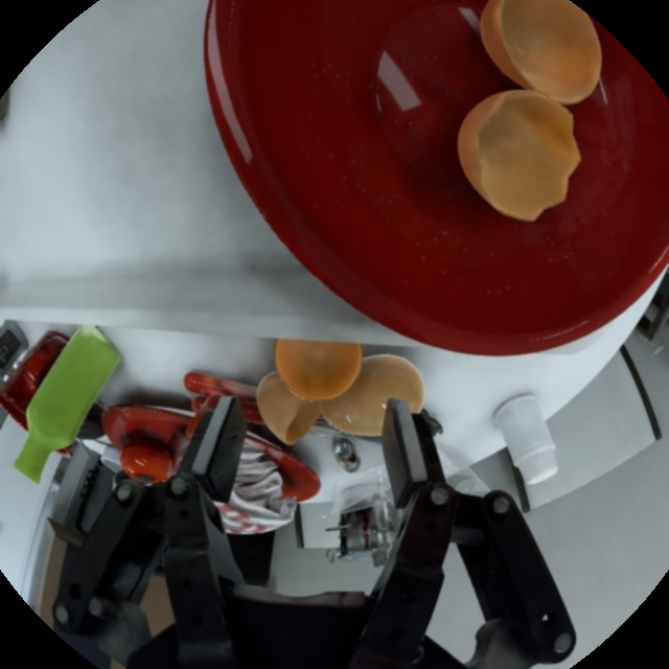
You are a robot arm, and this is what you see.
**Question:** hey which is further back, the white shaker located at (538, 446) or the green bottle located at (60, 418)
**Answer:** the white shaker

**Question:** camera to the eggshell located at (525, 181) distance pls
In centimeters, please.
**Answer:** 7.9 centimetres

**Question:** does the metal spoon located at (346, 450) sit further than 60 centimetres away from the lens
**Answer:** nope

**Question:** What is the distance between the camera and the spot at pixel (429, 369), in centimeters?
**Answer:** 17.9 centimetres

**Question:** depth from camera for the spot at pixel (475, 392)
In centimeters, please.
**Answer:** 19.6 centimetres

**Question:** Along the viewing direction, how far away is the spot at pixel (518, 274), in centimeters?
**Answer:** 9.2 centimetres

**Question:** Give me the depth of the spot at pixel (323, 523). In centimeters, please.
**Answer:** 68.6 centimetres

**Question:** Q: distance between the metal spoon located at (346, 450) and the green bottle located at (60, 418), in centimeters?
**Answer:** 23.2 centimetres

